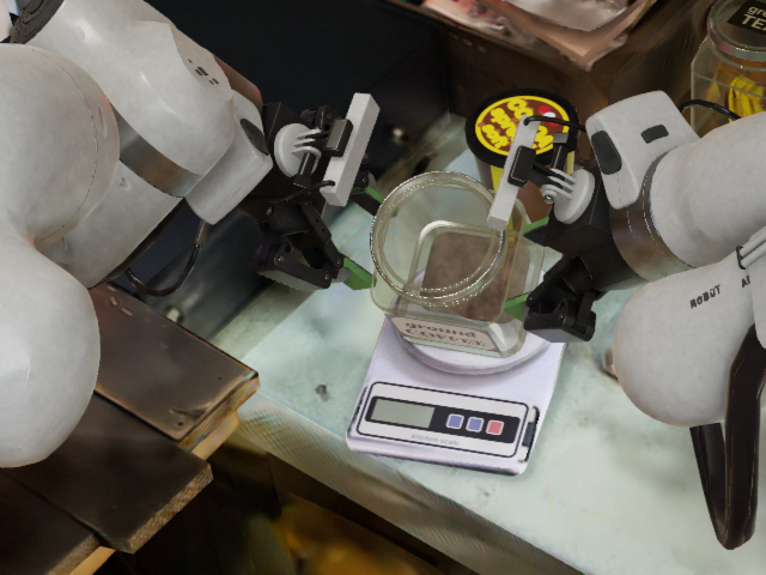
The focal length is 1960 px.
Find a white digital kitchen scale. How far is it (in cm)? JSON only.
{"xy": [403, 383], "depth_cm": 157.4}
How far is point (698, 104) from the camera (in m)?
1.417
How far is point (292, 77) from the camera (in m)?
1.732
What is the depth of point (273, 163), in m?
1.400
